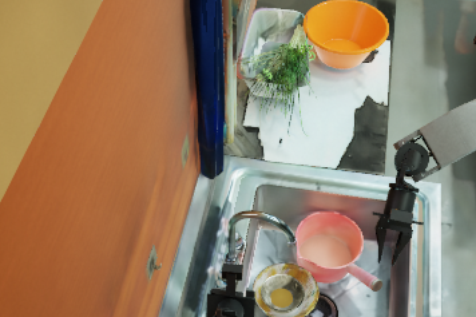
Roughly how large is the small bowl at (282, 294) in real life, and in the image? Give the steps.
Physical size ≈ 10.9 cm
Edge pixels: (267, 278), (296, 307)
Size in the image = sqrt((296 - 267)^2 + (307 - 278)^2) = 41 px
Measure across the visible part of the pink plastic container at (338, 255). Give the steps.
Physical size ≈ 18.0 cm
Edge pixels: (335, 282), (345, 216)
Size in the image = sqrt((345 - 335)^2 + (282 - 216)^2) = 67 px
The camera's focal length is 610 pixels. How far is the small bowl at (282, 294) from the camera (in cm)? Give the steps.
Depth = focal length * physical size / size in the image = 610 * 10.9 / 41 = 162.2 cm
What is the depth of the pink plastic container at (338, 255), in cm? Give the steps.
Depth = focal length * physical size / size in the image = 610 * 18.0 / 67 = 163.9 cm
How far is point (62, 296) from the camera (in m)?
0.733
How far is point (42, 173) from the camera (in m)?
0.628
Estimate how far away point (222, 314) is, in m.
1.213
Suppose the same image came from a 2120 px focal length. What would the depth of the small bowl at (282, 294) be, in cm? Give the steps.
Depth = focal length * physical size / size in the image = 2120 * 10.9 / 41 = 563.6 cm
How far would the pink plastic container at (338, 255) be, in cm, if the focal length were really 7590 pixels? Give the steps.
Depth = focal length * physical size / size in the image = 7590 * 18.0 / 67 = 2039.1 cm
